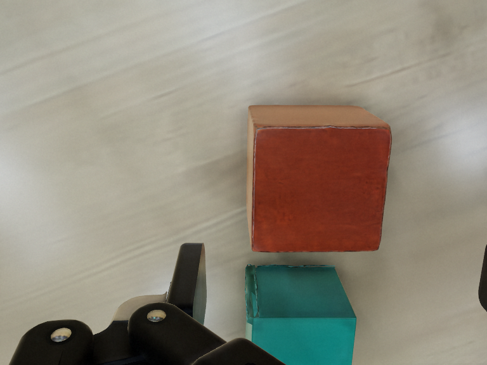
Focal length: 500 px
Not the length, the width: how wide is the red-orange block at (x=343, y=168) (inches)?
2.1 inches
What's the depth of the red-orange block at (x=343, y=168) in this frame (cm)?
18.2 centimeters
